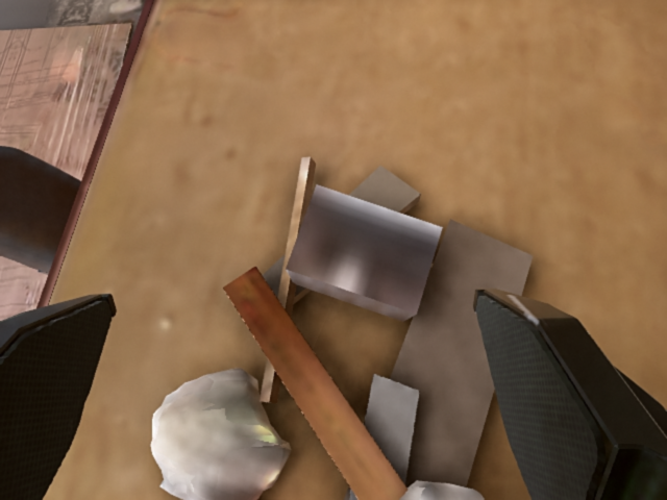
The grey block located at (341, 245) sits 179 mm from the camera.
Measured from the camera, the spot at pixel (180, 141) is 253 mm away.
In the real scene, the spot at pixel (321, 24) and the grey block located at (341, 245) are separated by 161 mm, point to point.
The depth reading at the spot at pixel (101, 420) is 204 mm.
